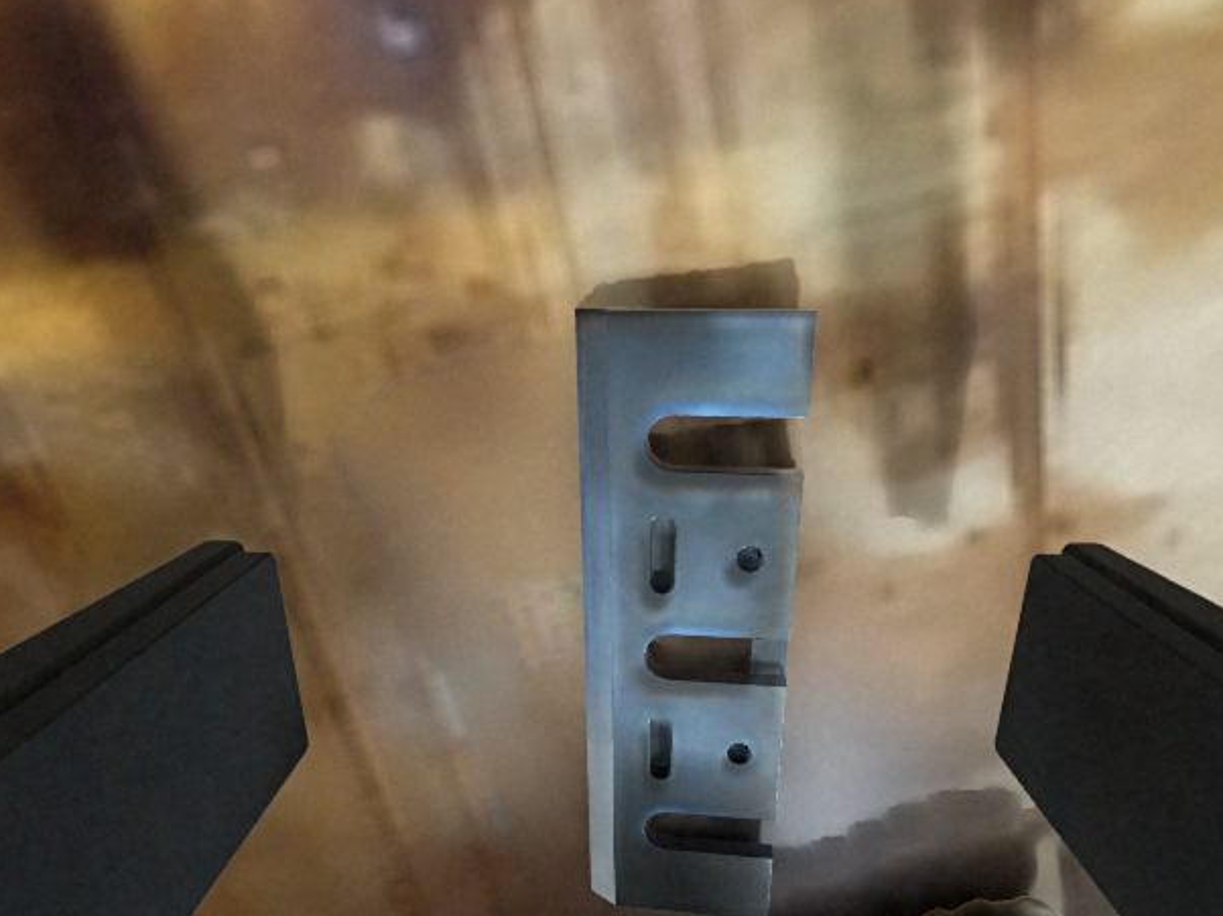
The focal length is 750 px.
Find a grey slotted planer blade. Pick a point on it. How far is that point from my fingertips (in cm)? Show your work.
Where the fingertips would meet: at (653, 654), depth ≈ 7.6 cm
Grey slotted planer blade: at (649, 360), depth ≈ 8.3 cm
Ahead = object depth − fingertip depth = 8.3 − 7.6 = 0.7 cm
Right of the fingertips ≈ 0.0 cm
Down from the fingertips ≈ -3.1 cm
Straight-line distance = √(ahead² + right² + down²) = √(0.7² + 0.0² + (-3.1)²) = 3.2 cm
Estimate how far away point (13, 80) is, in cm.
7.6
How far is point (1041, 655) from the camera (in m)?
0.070
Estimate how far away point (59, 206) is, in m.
0.080
